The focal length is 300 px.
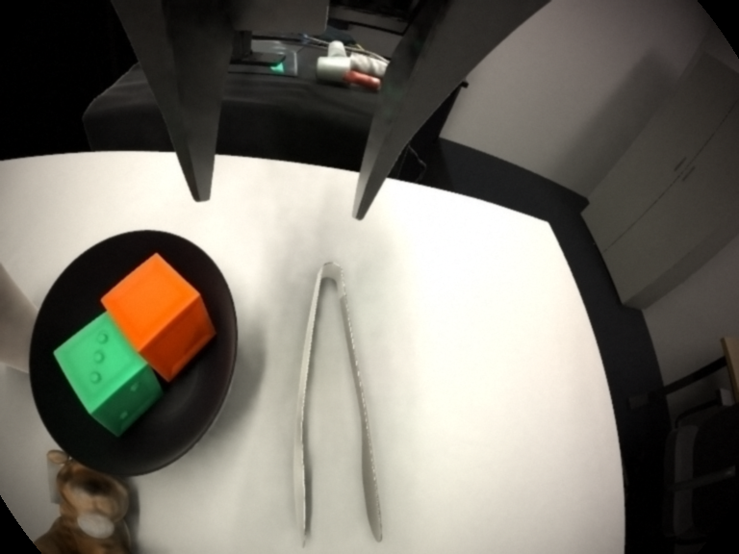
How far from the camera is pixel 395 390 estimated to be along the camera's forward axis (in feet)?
0.765

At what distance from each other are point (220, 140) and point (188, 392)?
0.362 metres

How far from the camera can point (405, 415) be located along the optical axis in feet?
0.731

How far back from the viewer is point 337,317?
10.13 inches

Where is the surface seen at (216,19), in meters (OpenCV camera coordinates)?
(-0.054, -0.090, 0.066)

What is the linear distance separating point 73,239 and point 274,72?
1.370 feet

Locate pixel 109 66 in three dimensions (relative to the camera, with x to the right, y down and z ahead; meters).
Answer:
(-1.055, -0.852, 0.638)

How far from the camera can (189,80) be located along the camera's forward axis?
6.5cm

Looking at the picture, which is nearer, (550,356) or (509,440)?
(509,440)

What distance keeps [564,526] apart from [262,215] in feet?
1.536

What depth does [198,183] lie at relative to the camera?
93mm

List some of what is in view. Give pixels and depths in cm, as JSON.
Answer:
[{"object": "orange-red block", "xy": [155, 288], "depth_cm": 15.5}, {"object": "short white cylinder", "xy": [336, 67], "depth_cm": 40.6}, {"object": "green block", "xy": [113, 369], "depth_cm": 12.6}]

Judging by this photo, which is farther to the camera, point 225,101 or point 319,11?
point 225,101

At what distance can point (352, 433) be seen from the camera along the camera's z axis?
0.675 feet

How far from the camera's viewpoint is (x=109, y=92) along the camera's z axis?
0.307 metres

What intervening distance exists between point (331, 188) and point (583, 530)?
19.96 inches

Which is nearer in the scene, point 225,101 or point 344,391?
point 344,391

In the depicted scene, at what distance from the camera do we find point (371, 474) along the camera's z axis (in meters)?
0.179
